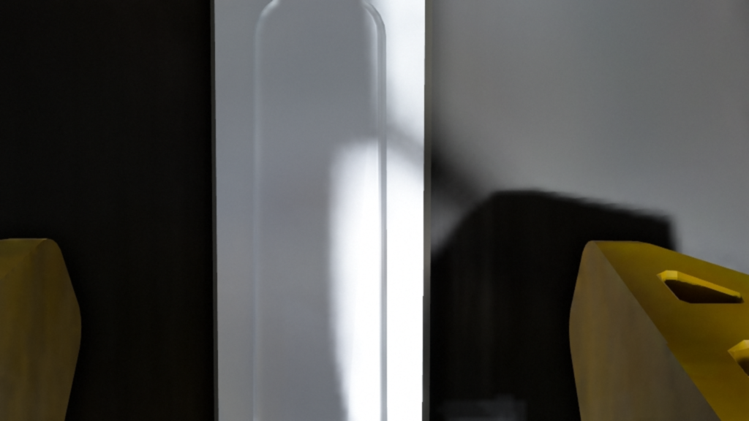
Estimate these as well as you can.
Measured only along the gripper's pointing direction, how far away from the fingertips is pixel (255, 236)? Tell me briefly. Close to 10 mm.
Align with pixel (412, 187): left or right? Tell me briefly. right
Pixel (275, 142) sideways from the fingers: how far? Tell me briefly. Just about 5 mm to the left.
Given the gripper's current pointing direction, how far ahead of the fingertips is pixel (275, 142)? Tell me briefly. Something like 17 mm.
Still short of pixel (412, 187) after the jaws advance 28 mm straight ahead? No.
